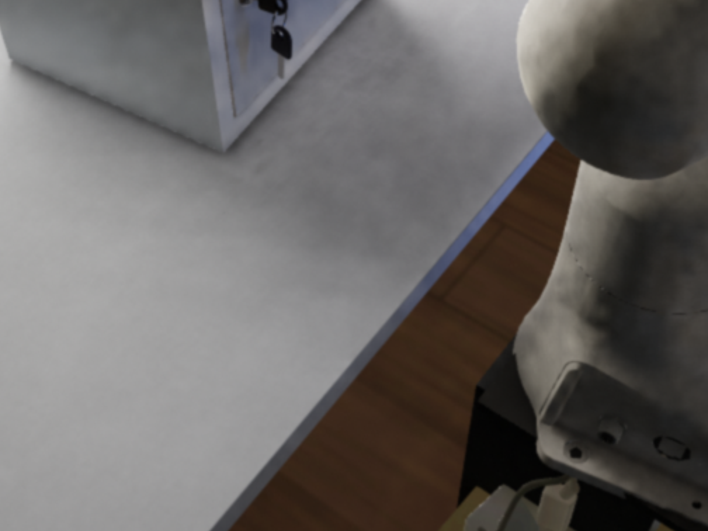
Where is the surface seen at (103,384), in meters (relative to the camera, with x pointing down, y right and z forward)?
(0.081, -0.172, 0.751)

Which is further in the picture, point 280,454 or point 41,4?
point 41,4

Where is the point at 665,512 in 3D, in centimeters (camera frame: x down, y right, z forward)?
(15.2, 19.2, 68.7)

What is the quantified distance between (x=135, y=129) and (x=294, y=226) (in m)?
0.17

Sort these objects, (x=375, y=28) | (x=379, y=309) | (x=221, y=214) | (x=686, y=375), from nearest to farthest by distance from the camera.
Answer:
(x=686, y=375)
(x=379, y=309)
(x=221, y=214)
(x=375, y=28)

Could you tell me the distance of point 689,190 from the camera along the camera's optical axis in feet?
1.81

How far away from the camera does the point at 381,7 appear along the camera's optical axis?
99.5 cm

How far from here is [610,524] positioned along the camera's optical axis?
2.509ft

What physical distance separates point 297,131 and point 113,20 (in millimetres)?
172

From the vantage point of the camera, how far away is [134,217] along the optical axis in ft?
2.77

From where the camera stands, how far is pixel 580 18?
16.66 inches

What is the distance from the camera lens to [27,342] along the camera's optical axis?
2.533ft

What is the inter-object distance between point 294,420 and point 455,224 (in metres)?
0.21

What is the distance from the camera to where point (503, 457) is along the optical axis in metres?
0.80

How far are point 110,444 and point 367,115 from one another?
35.1 centimetres

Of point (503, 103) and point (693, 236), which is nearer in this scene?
point (693, 236)

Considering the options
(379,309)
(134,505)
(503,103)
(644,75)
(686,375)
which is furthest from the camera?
(503,103)

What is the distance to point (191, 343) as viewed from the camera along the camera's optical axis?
77.1 centimetres

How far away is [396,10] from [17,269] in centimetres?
41.5

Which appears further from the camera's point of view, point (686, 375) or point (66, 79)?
point (66, 79)

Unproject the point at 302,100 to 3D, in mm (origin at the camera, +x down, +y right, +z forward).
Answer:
(-140, -43, 921)

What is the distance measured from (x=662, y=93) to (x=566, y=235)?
239 millimetres

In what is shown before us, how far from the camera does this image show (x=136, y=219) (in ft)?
2.76
